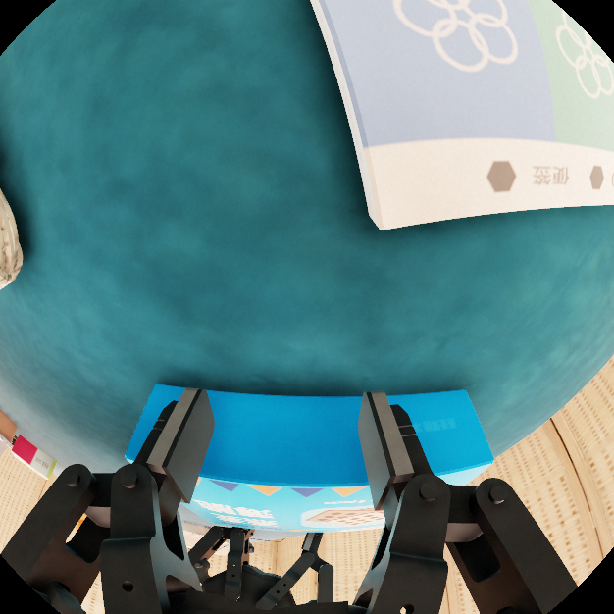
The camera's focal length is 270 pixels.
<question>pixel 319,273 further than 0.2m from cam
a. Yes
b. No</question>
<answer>b</answer>
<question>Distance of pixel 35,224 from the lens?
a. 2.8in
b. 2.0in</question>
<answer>a</answer>
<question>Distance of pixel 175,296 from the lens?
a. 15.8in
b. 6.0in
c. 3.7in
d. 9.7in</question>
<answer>c</answer>
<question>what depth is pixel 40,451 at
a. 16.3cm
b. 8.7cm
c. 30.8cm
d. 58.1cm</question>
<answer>c</answer>
